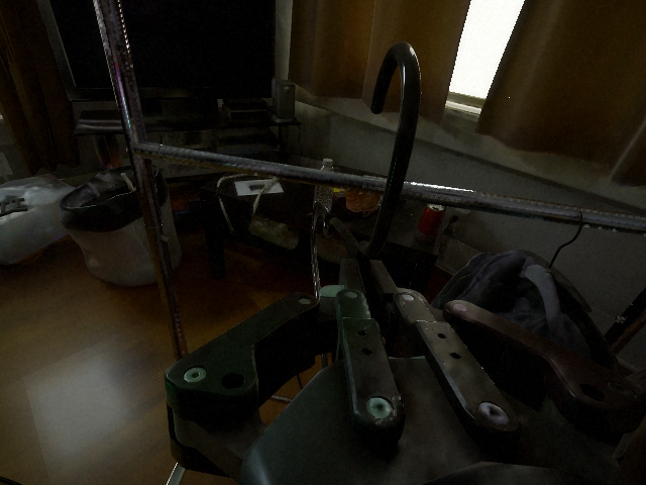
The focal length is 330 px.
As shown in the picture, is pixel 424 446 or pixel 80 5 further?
pixel 80 5

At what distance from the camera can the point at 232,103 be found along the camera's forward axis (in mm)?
1676

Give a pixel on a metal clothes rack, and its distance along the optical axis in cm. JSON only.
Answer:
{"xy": [127, 89], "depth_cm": 38.7}

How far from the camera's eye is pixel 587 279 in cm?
129.2

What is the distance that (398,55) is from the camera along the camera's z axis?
0.359 feet

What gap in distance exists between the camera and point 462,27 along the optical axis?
3.763 feet

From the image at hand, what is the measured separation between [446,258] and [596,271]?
22.96 inches

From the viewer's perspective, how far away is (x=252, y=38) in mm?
1611

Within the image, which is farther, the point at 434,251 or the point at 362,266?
the point at 434,251

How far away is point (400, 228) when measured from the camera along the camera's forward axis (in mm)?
1146

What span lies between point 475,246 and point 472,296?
111.4 centimetres

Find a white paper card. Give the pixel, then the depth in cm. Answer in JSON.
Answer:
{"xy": [257, 185], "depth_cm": 130.8}

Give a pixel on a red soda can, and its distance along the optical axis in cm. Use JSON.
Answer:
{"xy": [425, 234], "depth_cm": 106.5}

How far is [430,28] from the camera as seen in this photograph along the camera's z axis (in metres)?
1.260

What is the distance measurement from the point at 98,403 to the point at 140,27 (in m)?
1.513

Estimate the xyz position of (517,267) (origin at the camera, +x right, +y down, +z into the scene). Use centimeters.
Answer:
(29.1, 3.7, 49.7)

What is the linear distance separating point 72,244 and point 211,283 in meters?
0.770

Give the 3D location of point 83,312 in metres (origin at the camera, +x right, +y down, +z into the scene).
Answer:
(-0.929, 0.272, 1.246)

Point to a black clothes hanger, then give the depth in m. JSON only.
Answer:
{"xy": [408, 118], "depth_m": 0.103}

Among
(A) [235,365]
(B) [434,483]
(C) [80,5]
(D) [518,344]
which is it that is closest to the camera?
(B) [434,483]

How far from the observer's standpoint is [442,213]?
3.388 ft
